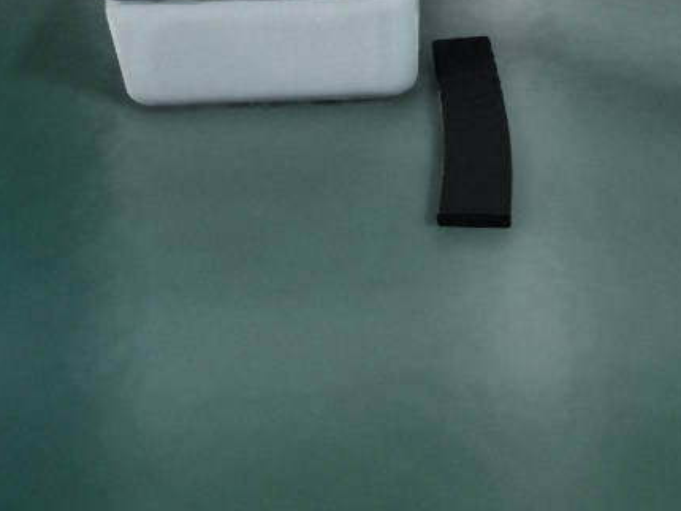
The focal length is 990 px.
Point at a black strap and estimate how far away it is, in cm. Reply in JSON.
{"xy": [474, 160], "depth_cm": 22.7}
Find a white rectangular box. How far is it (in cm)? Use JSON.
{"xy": [233, 40], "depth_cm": 24.2}
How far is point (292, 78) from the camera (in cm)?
24.9
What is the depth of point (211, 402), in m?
0.18
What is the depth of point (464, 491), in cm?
16.2
